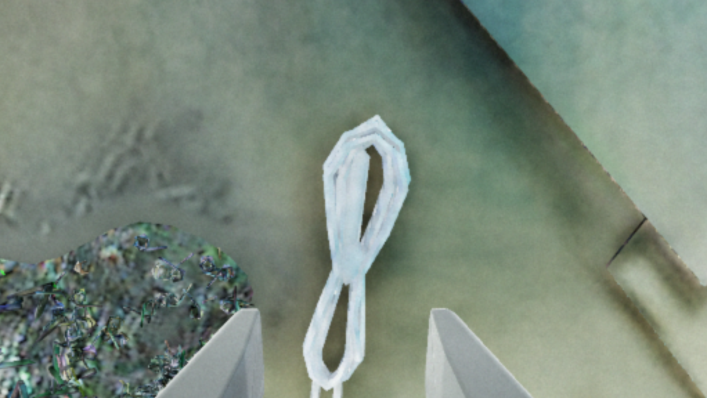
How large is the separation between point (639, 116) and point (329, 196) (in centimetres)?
5.8

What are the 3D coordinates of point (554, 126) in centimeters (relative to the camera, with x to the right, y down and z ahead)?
(3.7, -1.3, 15.0)

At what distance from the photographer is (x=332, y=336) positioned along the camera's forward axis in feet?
0.522

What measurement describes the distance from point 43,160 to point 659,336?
0.401 feet

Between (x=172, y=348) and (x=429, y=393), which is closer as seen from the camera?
(x=429, y=393)

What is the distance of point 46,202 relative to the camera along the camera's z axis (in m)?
0.152

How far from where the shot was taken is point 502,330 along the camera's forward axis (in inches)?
6.27

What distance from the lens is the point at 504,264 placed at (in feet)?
0.512

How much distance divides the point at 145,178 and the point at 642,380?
10.5 cm

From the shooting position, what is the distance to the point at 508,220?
0.154 metres

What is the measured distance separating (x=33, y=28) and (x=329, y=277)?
0.227 ft

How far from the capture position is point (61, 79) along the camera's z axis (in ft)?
0.481

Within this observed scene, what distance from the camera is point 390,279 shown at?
15.6 cm

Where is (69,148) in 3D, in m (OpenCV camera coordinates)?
(-0.052, -0.009, 0.150)

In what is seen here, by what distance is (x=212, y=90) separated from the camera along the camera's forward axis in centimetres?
14.7
